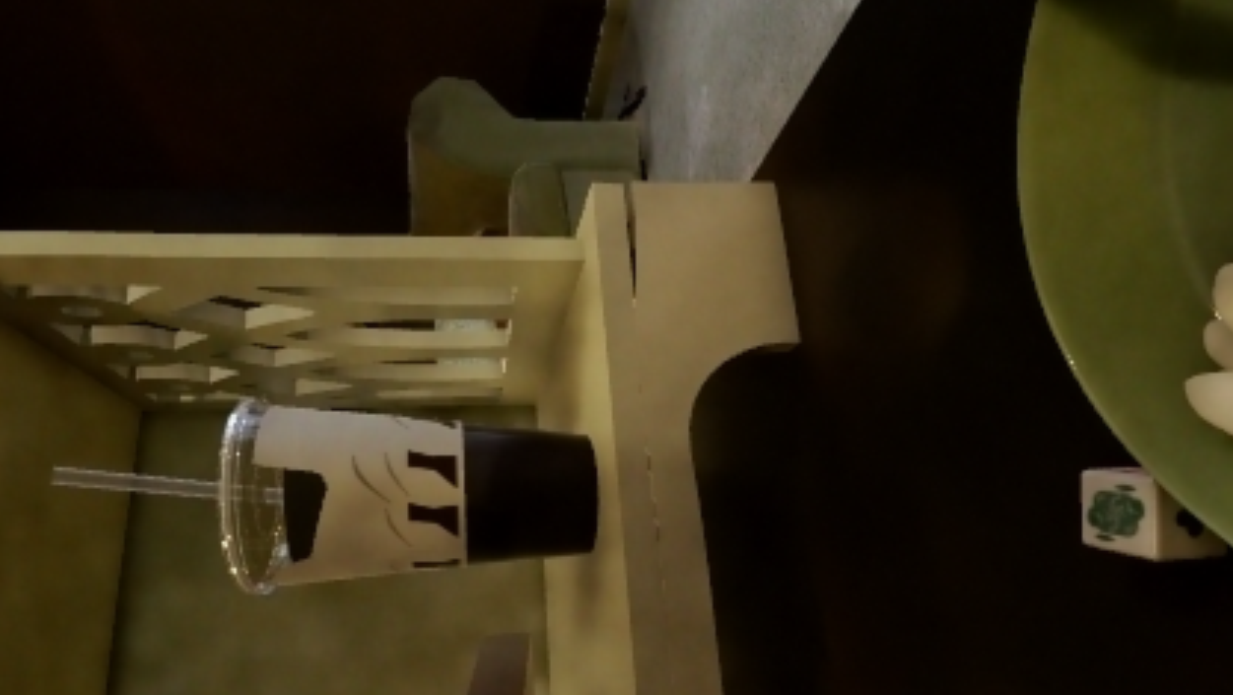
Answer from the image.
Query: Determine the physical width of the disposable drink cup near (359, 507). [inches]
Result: Something like 2.7 in.
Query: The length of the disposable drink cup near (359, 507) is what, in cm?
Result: It's about 15.0 cm long.
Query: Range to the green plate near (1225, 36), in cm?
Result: Close to 12.6 cm.
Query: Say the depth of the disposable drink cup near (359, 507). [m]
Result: About 0.280 m.
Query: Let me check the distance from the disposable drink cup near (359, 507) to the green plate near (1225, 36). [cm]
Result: Roughly 27.5 cm in a straight line.
